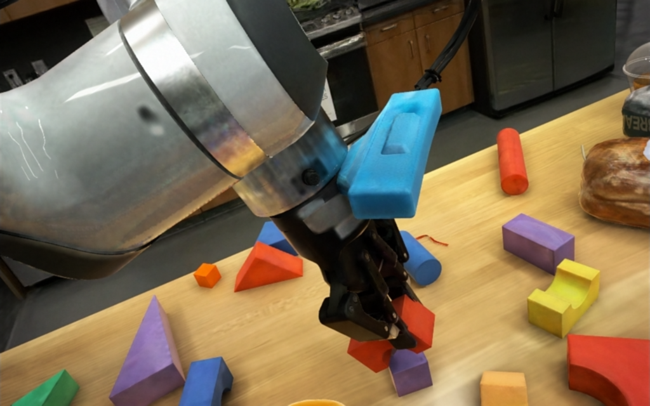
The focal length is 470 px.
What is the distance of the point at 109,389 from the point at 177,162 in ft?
1.634

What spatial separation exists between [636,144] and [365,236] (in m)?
0.412

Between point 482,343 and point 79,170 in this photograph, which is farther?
point 482,343

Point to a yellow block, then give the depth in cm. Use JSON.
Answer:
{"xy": [579, 278], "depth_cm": 49.6}

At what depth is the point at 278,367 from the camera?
54.5cm

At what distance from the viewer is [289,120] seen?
0.708ft

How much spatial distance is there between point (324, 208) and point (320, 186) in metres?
0.019

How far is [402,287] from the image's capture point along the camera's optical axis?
1.377 ft

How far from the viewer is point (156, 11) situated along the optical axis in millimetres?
199

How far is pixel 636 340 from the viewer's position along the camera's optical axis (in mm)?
418

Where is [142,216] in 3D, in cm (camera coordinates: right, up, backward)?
(-8.5, -0.6, -21.8)

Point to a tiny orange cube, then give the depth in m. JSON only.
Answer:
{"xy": [211, 277], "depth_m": 0.701}

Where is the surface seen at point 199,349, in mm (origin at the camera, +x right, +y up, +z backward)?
(-161, -188, -604)

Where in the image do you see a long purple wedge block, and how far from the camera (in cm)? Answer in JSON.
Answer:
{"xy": [147, 354], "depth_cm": 56.4}

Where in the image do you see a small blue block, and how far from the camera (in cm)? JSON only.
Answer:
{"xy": [197, 382], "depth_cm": 50.8}

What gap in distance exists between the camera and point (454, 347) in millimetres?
506

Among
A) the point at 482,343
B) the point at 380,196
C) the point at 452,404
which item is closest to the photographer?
the point at 380,196

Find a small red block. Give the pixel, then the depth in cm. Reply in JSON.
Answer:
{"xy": [409, 309], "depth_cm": 41.5}

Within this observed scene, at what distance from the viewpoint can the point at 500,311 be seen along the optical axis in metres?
0.530

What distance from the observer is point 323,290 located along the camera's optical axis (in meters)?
0.637

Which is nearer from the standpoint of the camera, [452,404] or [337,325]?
[337,325]

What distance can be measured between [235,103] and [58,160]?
0.078m
